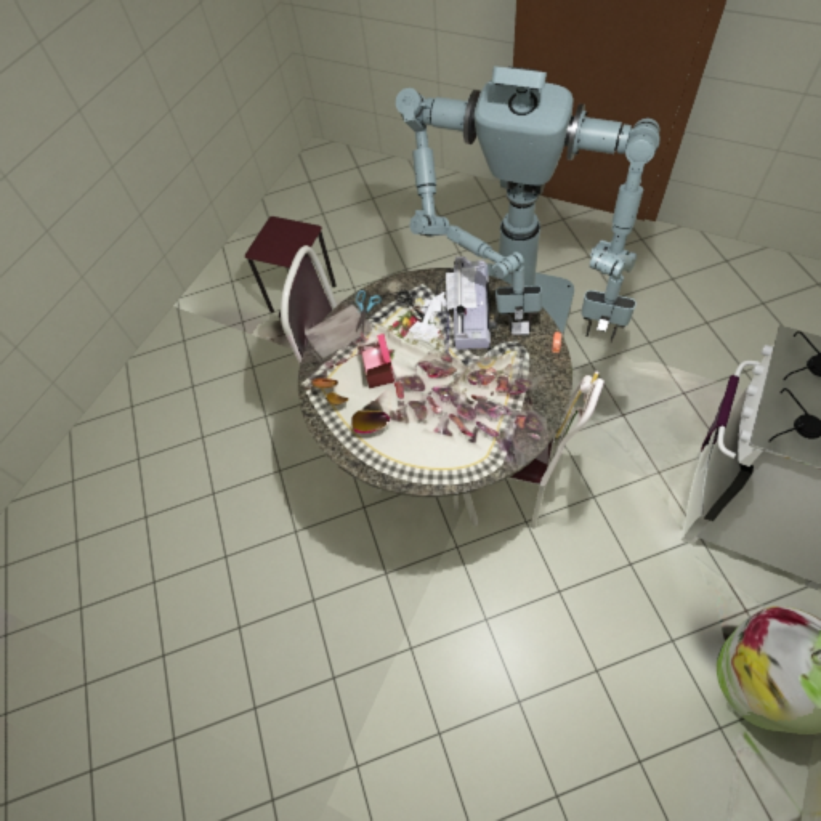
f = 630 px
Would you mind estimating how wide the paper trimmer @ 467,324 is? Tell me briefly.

The width of the paper trimmer @ 467,324 is 0.13 m.

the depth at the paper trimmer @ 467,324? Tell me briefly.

Along the camera's viewing axis, the paper trimmer @ 467,324 is 2.32 m out.

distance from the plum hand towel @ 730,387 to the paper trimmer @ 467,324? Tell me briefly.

As the crow flies, the plum hand towel @ 730,387 to the paper trimmer @ 467,324 is 0.96 m.

